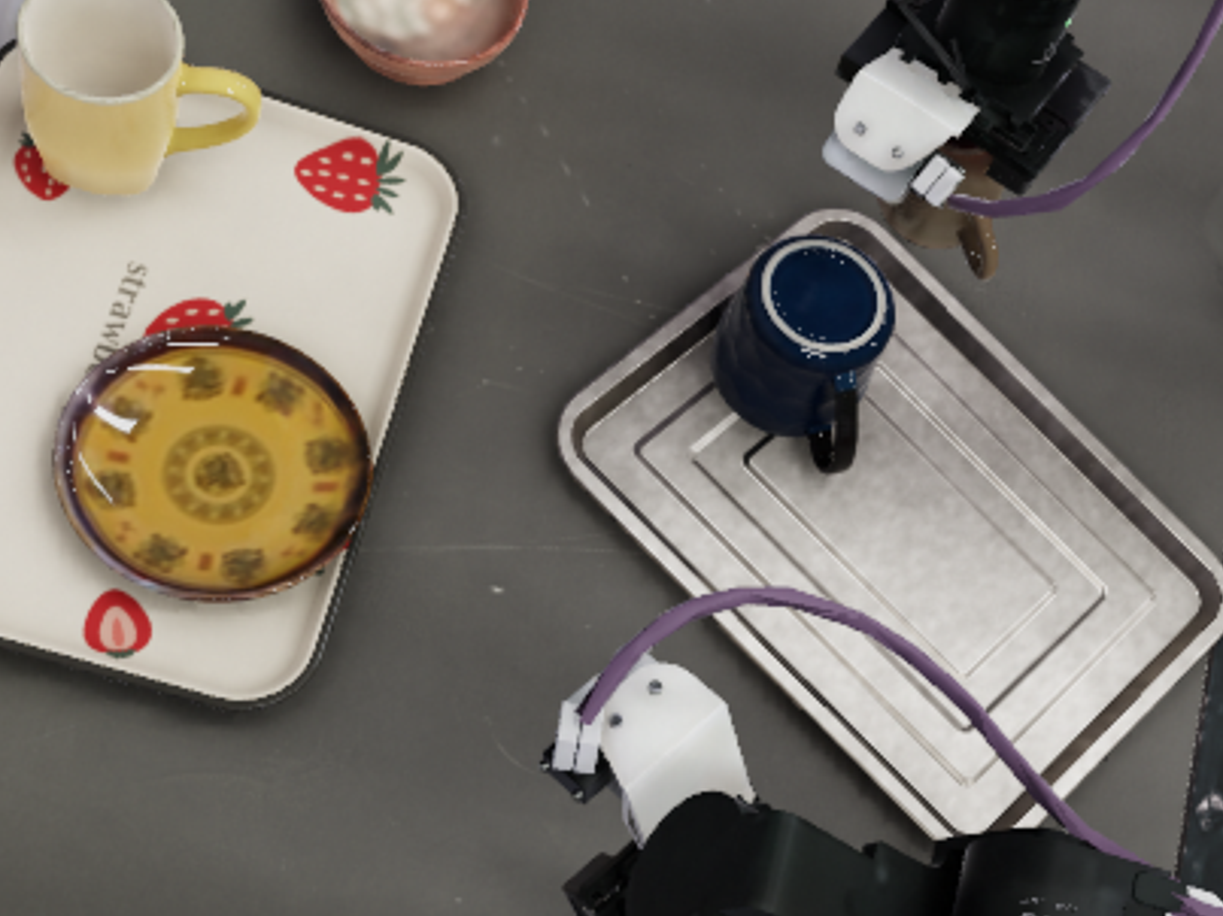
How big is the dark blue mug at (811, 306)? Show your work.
Real size ≈ 11.5 cm
Edges: (773, 433), (832, 237)
Apparent size = √((832 − 773)² + (433 − 237)²) = 205 px
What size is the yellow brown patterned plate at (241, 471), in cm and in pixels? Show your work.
Real size ≈ 15.5 cm
Edges: (106, 357), (318, 569)
Apparent size = √((318 − 106)² + (569 − 357)²) = 300 px
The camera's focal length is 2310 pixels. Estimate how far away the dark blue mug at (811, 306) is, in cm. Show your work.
Depth = focal length × real size / apparent size = 2310 × 11.5 / 205 = 129.6 cm
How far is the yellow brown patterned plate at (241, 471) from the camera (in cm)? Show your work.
Depth = focal length × real size / apparent size = 2310 × 15.5 / 300 = 119.3 cm
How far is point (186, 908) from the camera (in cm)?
112.0
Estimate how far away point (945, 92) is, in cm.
108.7
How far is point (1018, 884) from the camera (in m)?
0.759
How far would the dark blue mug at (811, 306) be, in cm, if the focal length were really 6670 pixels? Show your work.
Depth = focal length × real size / apparent size = 6670 × 11.5 / 205 = 374.2 cm
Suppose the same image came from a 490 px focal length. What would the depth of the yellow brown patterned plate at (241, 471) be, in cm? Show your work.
Depth = focal length × real size / apparent size = 490 × 15.5 / 300 = 25.3 cm
